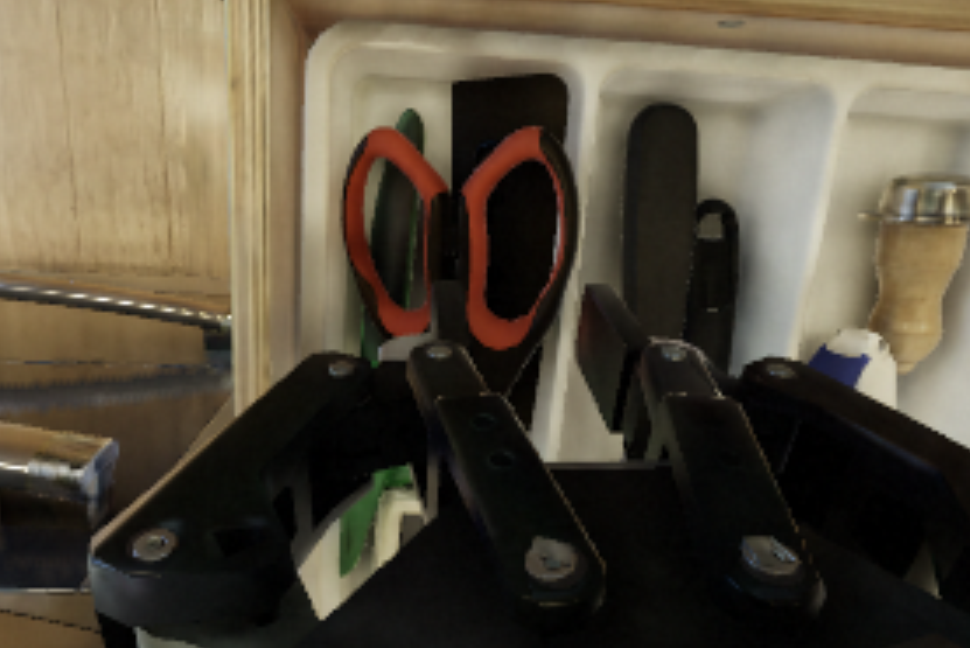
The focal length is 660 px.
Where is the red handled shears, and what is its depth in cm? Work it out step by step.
Location: (499, 373)
Opposite edges: (351, 260), (574, 260)
Apparent size = 574 - 351 = 223 px
True size: about 8.8 cm
Distance = focal length * true size / apparent size = 660 * 8.8 / 223 = 26.0 cm
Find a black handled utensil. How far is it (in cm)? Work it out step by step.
Location: (653, 176)
Opposite edges: (619, 217), (696, 222)
Apparent size = sqrt((696 - 619)^2 + (222 - 217)^2) = 77 px
True size: about 3.1 cm
Distance = focal length * true size / apparent size = 660 * 3.1 / 77 = 26.6 cm
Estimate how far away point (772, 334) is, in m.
0.264
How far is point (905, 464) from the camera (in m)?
0.101
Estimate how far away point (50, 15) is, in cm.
92.2
